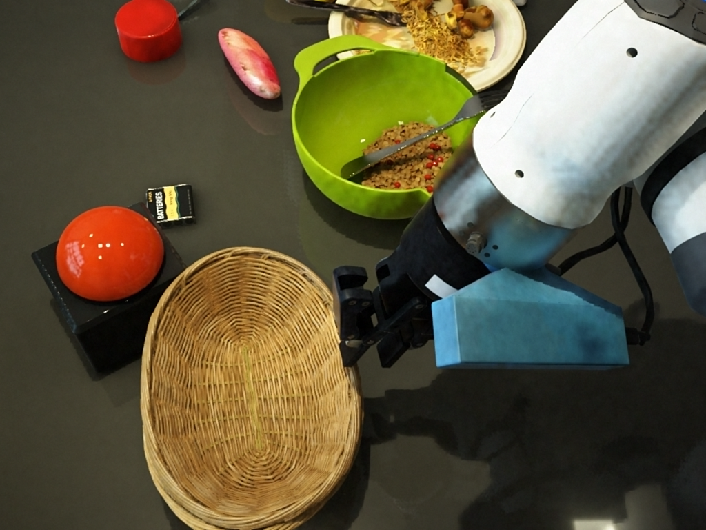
**Question:** I want to know how far the brown food near [432, 36] is from the spot at [26, 159]. Give it in inches. No need to be exact.
**Answer:** 18 inches.

**Question:** distance from camera to the red domed black box near [107, 299]? Give it in inches. No need to be exact.
**Answer:** 25 inches.

**Question:** Between the metal fork near [476, 101] and the red container near [149, 25], how much farther out is the latter? Give it in inches. No need to be exact.
**Answer:** 5 inches.

**Question:** What depth does the camera see the battery box near [163, 203] at? Give it in inches. No need to be exact.
**Answer:** 31 inches.

**Question:** Compared with the woven basket near [249, 421], is the brown food near [432, 36] closer to the camera? Write 1 for yes and 0 for no.
**Answer:** 0

**Question:** The woven basket near [249, 421] from the battery box near [163, 203], distance? Give it in inches. No need to be exact.
**Answer:** 10 inches.

**Question:** depth of the spot at [576, 67]
Give it in inches. No need to be exact.
**Answer:** 15 inches.

